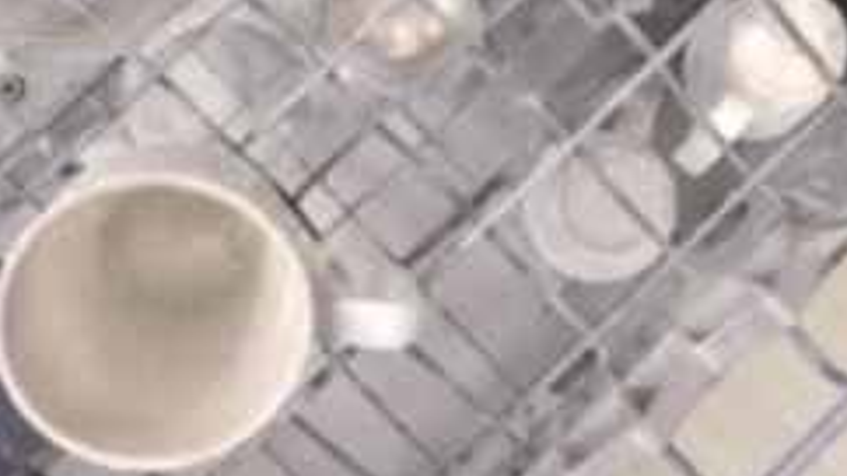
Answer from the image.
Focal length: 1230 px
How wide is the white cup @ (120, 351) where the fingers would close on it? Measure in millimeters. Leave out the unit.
75
